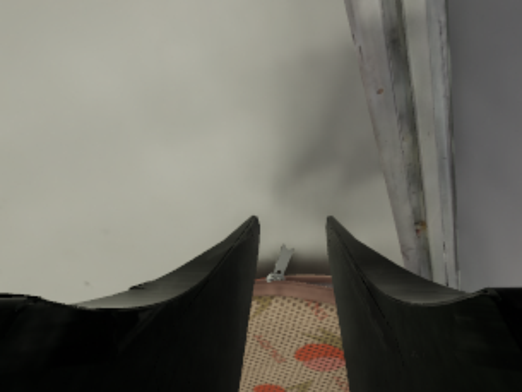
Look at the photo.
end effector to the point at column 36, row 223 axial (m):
0.016
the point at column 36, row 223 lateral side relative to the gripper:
left
